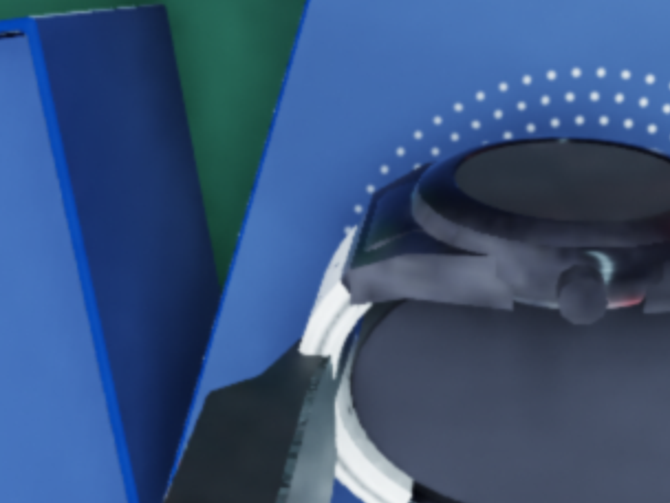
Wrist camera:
Tell me the distance between the camera and the watch located at (x=624, y=351). Answer in a sentence.
Answer: The photo places the watch located at (x=624, y=351) at a depth of 5.9 inches.
Where along the depth axis is point (x=508, y=76), counting from the camera? Answer in a sentence.
Answer: Point (x=508, y=76) is at a depth of 7.5 inches.
Estimate the distance between the camera and point (x=113, y=433). Answer in a sentence.
Answer: In this image, the depth of point (x=113, y=433) is roughly 8.6 inches.
Need depth of point (x=139, y=312) from the camera. Answer in a sentence.
Answer: The z-distance from the camera to point (x=139, y=312) is 9.2 inches.
Distance of the watch located at (x=624, y=351) relative to point (x=448, y=175)? Answer in a sentence.
Answer: The segment joining point (x=448, y=175) and the watch located at (x=624, y=351) has a length of 1.3 inches.
